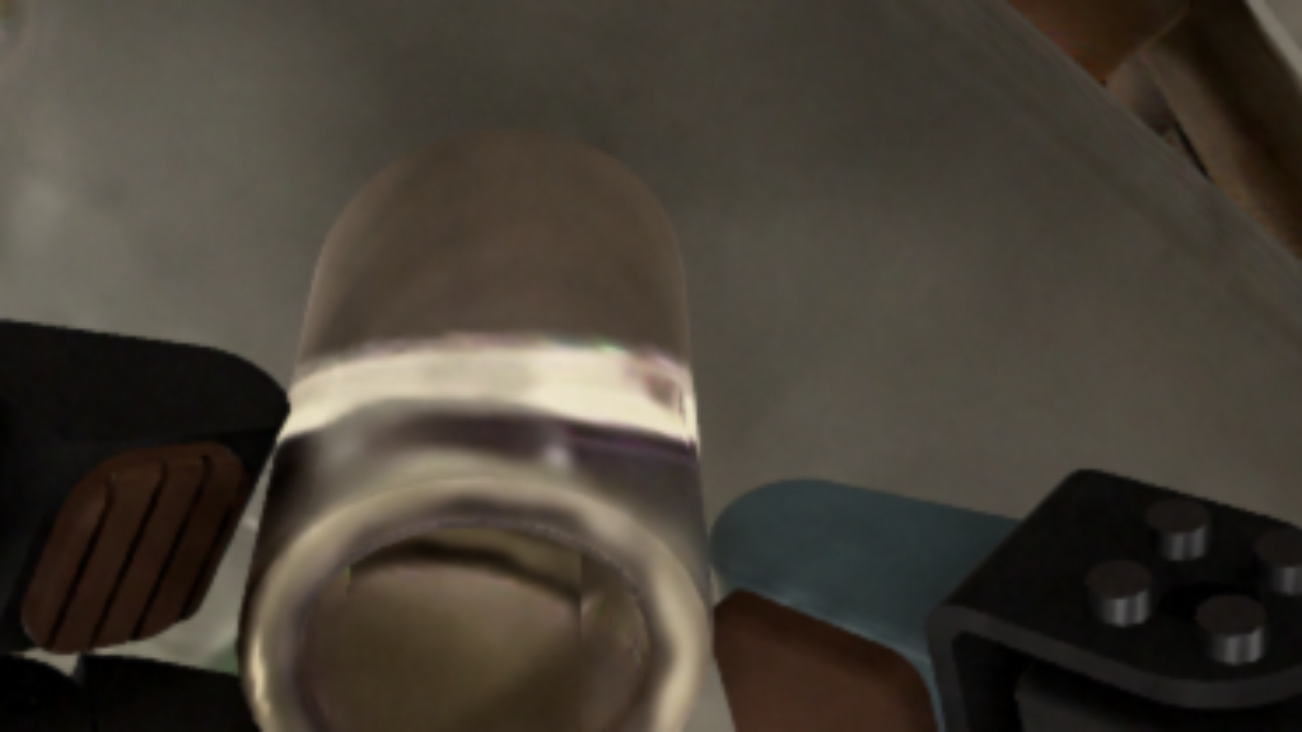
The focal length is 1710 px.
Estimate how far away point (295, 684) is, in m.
0.128
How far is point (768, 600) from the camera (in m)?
0.125
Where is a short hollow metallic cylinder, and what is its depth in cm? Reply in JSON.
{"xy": [512, 313], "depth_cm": 13.1}
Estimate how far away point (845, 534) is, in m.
0.127
